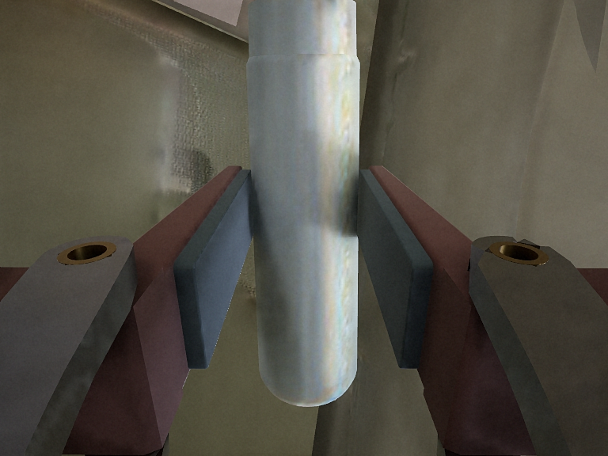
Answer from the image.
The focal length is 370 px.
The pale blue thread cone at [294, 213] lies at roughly 0.10 meters from the camera.
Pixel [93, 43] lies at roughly 0.19 meters from the camera.
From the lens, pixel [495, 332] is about 0.03 meters away.
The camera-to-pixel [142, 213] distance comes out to 0.20 meters.
